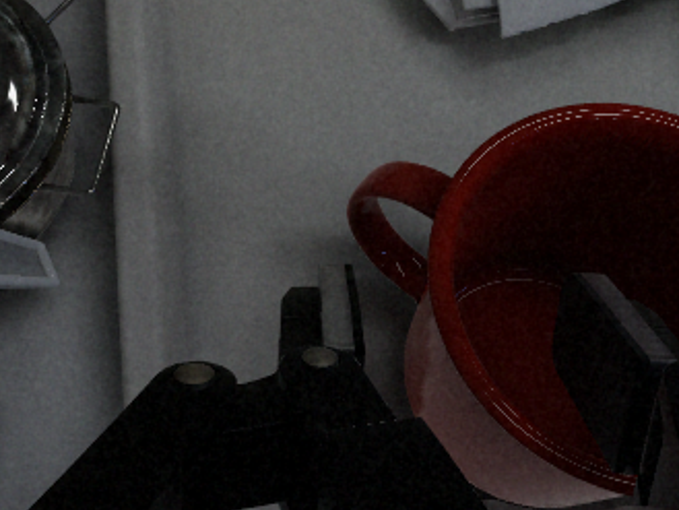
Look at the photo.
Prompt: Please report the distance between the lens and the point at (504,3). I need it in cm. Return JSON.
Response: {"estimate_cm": 27.7}

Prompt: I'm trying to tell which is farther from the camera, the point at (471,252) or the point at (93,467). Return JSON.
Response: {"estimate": "point at (471,252)"}

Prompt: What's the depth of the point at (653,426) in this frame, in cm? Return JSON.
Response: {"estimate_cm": 12.9}

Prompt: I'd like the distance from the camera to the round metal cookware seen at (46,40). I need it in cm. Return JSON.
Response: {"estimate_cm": 24.4}

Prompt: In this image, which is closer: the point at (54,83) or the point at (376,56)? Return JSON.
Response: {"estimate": "point at (54,83)"}

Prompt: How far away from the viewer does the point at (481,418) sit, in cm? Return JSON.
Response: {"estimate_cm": 18.5}

